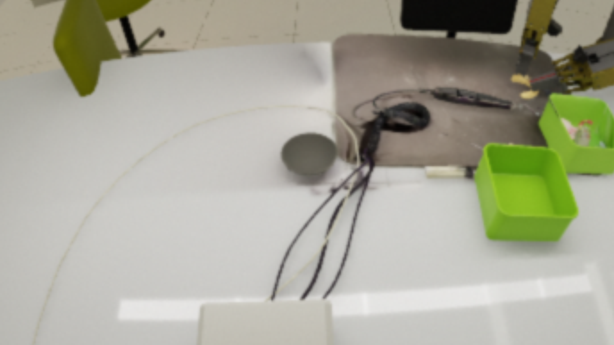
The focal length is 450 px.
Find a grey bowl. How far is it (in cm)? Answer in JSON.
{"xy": [309, 145], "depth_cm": 72.7}
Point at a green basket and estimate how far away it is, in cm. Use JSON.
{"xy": [545, 199], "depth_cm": 65.6}
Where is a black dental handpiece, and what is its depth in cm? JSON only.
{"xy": [470, 99], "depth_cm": 76.8}
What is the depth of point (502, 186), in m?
0.673
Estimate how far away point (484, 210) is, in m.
0.632
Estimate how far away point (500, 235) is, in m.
0.606
